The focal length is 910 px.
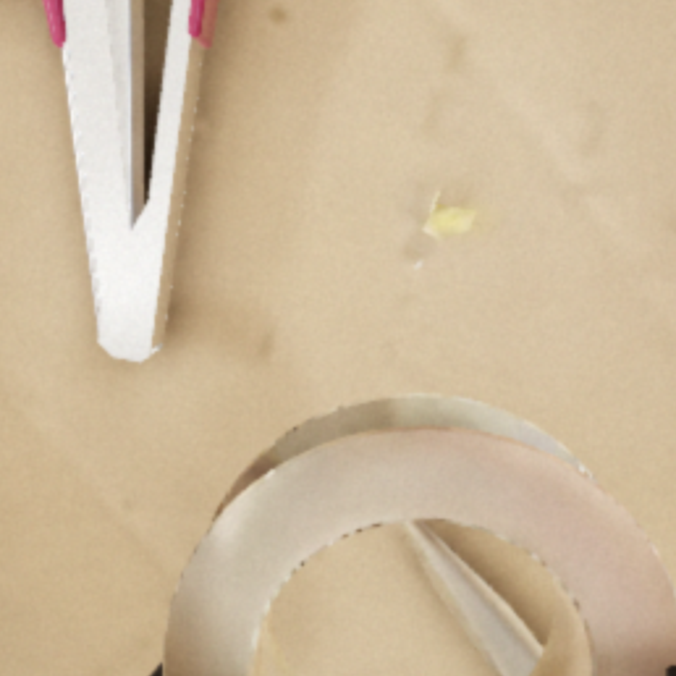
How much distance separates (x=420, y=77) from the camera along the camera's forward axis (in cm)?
23.2

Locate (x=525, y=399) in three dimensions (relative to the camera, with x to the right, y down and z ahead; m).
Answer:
(0.049, 0.017, 0.240)

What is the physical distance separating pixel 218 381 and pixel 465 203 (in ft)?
0.253

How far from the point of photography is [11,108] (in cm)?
23.5

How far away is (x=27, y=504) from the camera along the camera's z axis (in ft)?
0.810

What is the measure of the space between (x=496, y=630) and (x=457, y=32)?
0.150m

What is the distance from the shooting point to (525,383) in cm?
23.9

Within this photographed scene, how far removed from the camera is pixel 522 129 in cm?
23.2

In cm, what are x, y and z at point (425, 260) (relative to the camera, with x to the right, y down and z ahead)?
(2.2, -1.8, 23.7)

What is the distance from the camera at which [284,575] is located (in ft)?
0.288

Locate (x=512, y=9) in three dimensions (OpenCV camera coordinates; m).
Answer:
(0.040, -0.075, 0.230)

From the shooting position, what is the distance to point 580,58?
230 millimetres

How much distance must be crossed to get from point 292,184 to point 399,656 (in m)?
0.131

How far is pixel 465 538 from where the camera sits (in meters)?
0.245

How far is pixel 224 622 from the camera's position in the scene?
89mm

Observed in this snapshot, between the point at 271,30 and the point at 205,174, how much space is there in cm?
3.6
